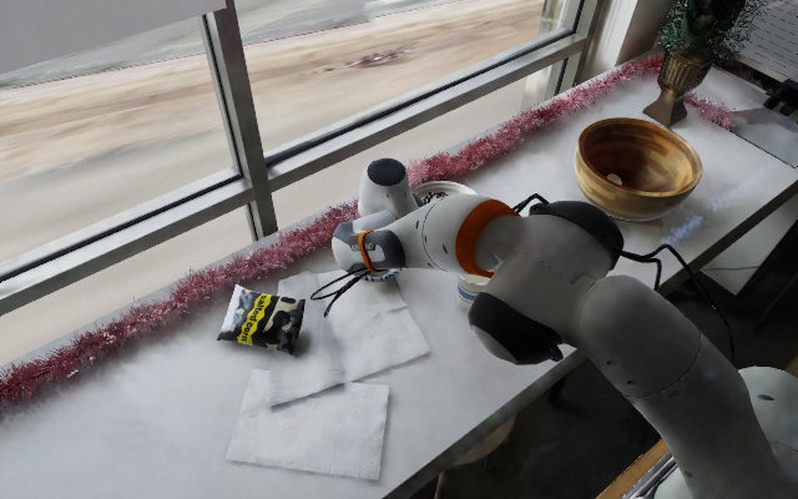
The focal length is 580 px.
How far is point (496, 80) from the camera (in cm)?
176.7
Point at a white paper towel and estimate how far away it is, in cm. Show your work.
Location: (304, 442)
Edges: (238, 414), (384, 433)
Apparent size = sqrt((384 - 238)^2 + (433 - 414)^2) = 147 px
Actual size ≈ 27.8 cm
Distance = focal length * actual size / apparent size = 580 * 27.8 / 147 = 109.7 cm
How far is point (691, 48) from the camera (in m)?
1.568
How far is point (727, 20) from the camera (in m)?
1.454
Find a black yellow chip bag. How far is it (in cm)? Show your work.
Location: (253, 313)
Edges: (226, 312), (300, 328)
Apparent size = sqrt((300 - 226)^2 + (328 - 312)^2) = 76 px
Actual size ≈ 16.0 cm
Distance = focal length * actual size / apparent size = 580 * 16.0 / 76 = 122.1 cm
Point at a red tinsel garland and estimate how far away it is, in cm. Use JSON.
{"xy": [56, 367], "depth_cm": 111.7}
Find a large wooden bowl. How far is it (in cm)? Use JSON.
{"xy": [625, 147], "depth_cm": 153.6}
